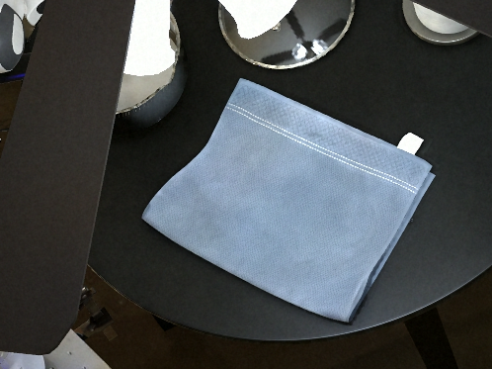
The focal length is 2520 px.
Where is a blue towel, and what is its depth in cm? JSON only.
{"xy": [284, 213], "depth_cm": 443.1}
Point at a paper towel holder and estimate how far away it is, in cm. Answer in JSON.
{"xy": [411, 11], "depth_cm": 453.0}
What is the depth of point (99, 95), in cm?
290.5
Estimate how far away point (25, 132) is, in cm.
290.3
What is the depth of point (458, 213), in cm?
437.3
